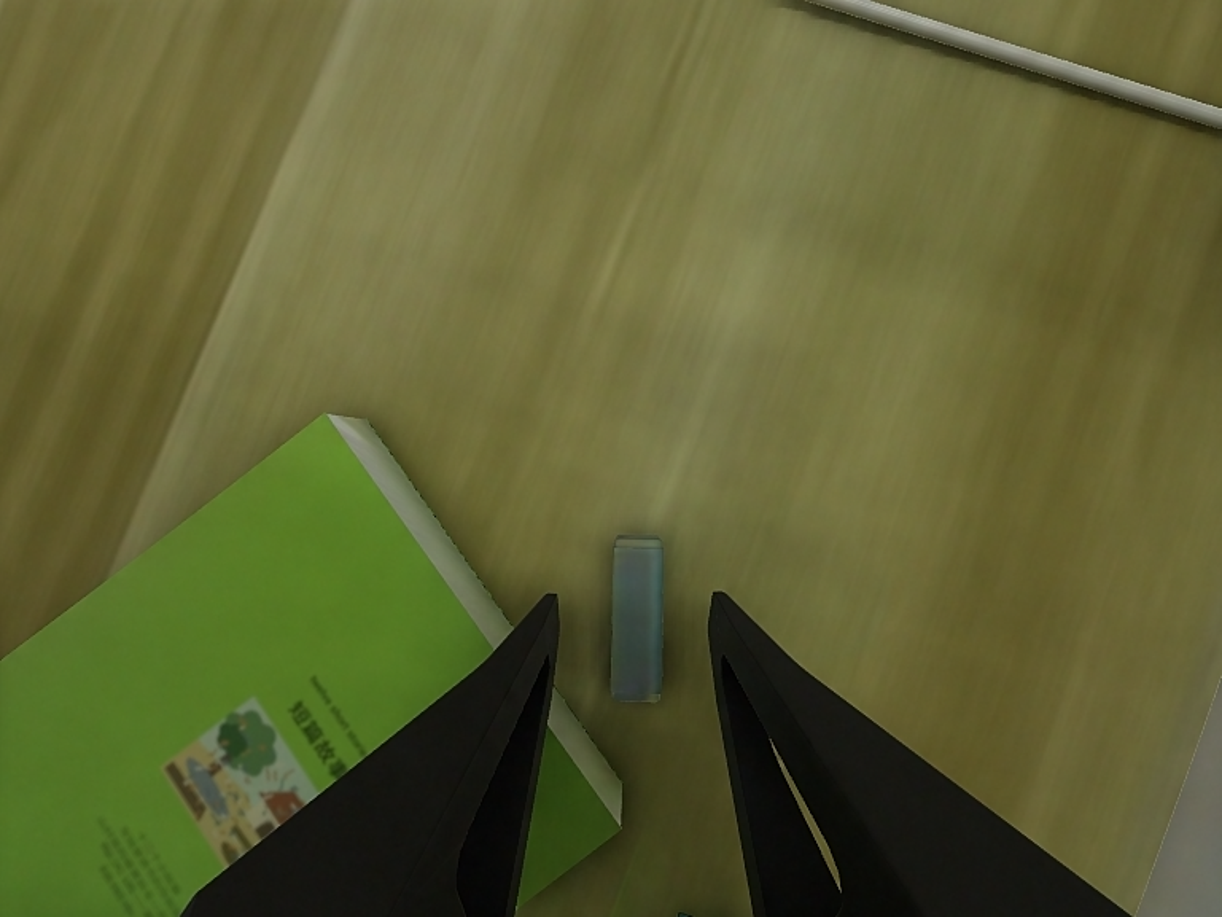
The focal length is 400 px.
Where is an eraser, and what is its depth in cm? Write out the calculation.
Position in the image: (643, 632)
Opposite edges: (637, 535), (637, 702)
Span in the image = 702 - 535 = 167 px
Real span ~ 5.1 cm
Depth = focal length * real span / span in the image = 400 * 5.1 / 167 = 12.2 cm
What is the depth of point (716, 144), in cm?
14.1
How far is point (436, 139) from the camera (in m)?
0.144
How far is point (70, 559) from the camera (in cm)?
14.3
